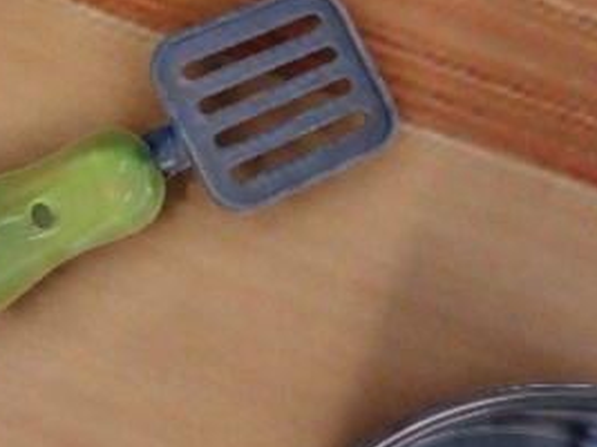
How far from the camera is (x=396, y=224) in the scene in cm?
18.4

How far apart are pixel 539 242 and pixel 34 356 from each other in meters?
0.094

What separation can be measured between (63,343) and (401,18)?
0.283 ft

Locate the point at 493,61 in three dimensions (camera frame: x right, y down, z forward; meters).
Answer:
(0.036, -0.030, 0.188)

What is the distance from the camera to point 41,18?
18.4 cm

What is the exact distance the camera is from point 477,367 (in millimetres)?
182

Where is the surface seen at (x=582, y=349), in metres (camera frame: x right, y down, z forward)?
(0.050, 0.022, 0.184)

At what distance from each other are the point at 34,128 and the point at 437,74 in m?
0.075

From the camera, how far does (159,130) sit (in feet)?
0.567

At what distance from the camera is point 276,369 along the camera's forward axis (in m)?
0.180

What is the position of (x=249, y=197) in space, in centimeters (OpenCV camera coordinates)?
(-0.8, -0.4, 17.1)

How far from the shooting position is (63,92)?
0.600 ft

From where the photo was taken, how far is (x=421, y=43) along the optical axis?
188mm

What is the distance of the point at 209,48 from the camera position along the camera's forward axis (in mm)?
174

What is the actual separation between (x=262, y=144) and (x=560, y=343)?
0.064 m

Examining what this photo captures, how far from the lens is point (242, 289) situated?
0.181 meters
